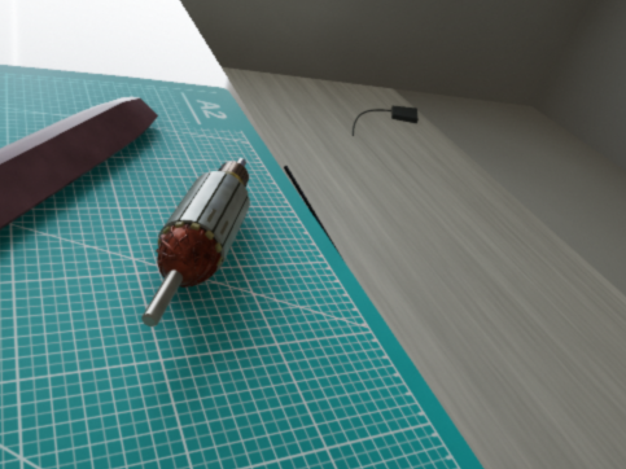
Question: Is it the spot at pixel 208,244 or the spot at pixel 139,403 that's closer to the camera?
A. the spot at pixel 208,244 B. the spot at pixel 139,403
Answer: B. the spot at pixel 139,403

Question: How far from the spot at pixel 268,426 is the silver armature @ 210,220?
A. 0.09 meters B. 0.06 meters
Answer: A. 0.09 meters

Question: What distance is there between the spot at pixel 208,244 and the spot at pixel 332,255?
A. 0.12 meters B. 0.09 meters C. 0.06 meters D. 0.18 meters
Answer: B. 0.09 meters

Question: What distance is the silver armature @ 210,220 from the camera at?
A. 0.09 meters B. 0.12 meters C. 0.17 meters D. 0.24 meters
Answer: D. 0.24 meters

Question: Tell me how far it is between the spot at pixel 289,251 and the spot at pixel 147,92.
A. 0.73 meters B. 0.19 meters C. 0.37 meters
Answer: B. 0.19 meters

